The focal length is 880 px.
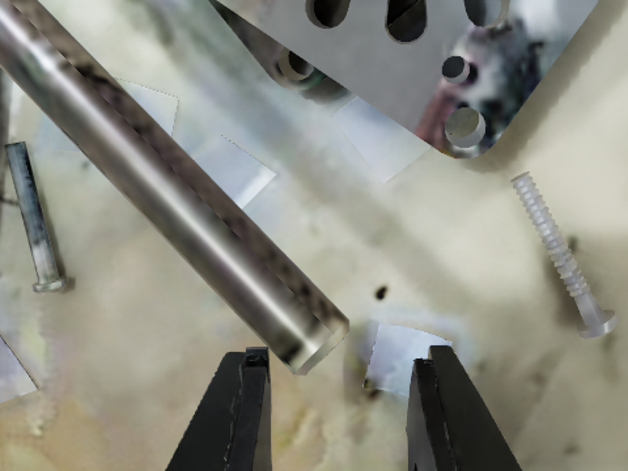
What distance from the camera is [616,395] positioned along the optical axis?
0.527ft

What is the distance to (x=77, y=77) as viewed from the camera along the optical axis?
0.271ft

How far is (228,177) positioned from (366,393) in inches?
1.90

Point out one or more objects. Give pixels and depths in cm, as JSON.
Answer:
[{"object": "square stator plate", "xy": [414, 83], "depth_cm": 12.7}, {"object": "dark grey bolt", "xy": [43, 283], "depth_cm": 16.2}]

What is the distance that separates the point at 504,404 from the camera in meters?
0.163

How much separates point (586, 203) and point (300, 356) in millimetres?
90

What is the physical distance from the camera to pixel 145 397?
171mm

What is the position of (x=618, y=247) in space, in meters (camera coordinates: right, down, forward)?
(0.054, 0.002, 0.154)

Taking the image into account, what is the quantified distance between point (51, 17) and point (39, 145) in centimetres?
7.9

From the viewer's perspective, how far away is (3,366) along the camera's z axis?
0.563 ft

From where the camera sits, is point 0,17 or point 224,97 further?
point 224,97

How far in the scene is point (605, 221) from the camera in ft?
0.503

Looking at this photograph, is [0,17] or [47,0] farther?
[47,0]

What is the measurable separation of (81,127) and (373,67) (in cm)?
5.6

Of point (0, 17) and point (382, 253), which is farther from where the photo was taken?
point (382, 253)

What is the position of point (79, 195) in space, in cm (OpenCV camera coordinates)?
(-4.3, -0.7, 16.2)

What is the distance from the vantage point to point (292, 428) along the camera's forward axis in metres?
0.169

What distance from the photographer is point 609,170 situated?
15.1 cm
